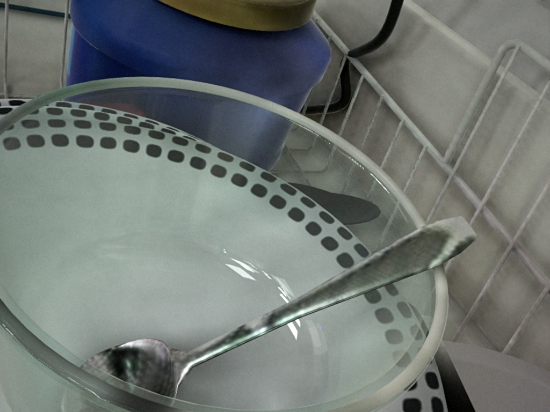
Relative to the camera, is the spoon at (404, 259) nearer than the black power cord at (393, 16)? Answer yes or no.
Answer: yes
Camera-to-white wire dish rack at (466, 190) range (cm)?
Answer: 42.7
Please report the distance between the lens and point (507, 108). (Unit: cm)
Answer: 43.7
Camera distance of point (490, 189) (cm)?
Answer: 40.3
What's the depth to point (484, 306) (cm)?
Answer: 46.4
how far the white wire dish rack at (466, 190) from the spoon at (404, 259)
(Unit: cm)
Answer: 21.1
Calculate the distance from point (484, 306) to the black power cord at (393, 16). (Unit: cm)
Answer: 21.1
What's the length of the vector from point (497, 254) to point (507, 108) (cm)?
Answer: 9.6
